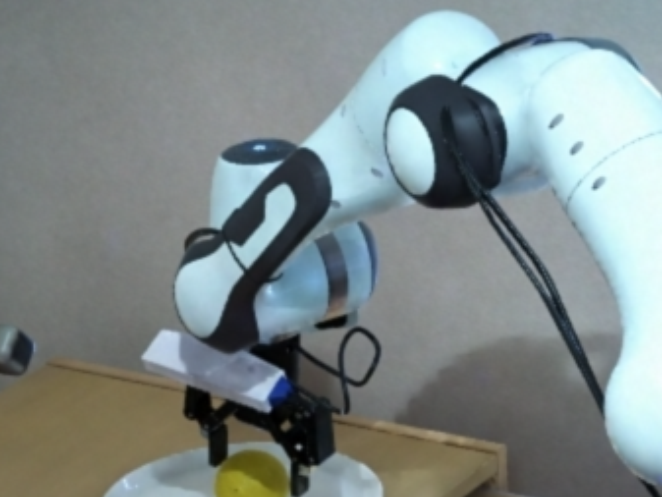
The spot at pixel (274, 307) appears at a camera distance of 3.1 meters.
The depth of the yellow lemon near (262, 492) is 3.3 meters.
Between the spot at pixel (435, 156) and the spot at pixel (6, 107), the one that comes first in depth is the spot at pixel (435, 156).
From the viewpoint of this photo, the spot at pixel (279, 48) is 3.6 meters away.
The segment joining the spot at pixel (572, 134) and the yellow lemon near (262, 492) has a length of 0.8 meters.
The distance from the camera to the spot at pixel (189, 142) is 3.7 meters.
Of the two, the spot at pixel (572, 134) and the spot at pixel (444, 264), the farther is the spot at pixel (444, 264).
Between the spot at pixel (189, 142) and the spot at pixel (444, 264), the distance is 0.3 meters.
